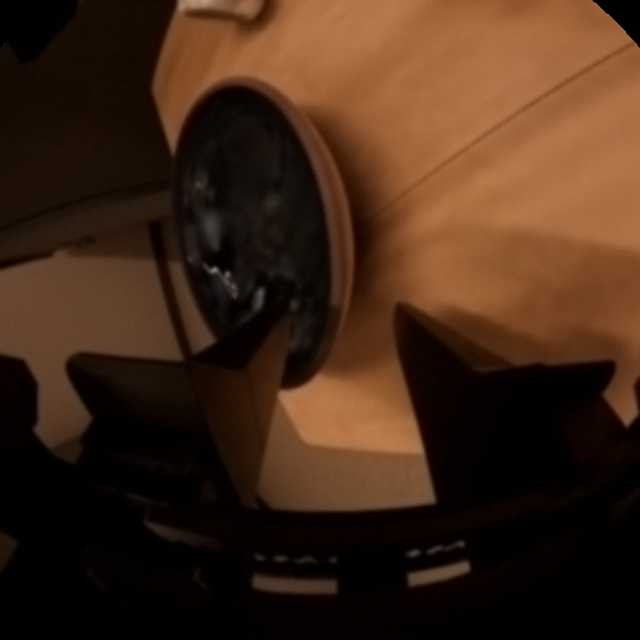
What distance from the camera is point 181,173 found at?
7.95 inches

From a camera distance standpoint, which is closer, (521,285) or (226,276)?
(521,285)

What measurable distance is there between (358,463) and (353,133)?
120.3cm

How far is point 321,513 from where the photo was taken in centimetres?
4.2

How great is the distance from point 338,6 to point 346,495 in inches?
64.02

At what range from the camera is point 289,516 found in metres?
0.04

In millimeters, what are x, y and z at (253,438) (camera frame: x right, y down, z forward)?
(-17, 30, 68)

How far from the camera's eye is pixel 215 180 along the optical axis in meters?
0.21

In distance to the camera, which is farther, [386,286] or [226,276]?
[226,276]

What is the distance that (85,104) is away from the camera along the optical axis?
287 millimetres

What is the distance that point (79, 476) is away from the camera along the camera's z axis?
0.04 metres

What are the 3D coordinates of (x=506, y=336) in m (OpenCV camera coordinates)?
(0.085, 0.008, 0.113)

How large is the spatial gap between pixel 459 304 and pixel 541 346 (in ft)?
0.15

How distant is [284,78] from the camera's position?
145 mm

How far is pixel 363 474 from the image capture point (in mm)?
1108

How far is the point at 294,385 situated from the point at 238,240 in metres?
0.14

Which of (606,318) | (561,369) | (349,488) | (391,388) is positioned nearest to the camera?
(561,369)
